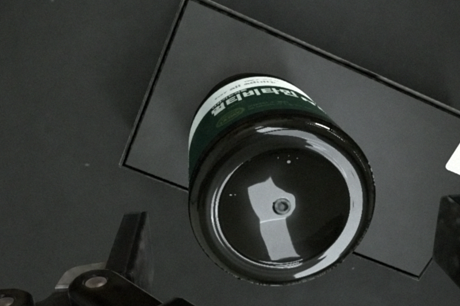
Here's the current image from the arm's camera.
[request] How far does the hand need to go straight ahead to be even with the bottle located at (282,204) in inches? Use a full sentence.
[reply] Projected onto the approach axis, the distance from the fingertips to the bottle located at (282,204) comes to 0.3 in.
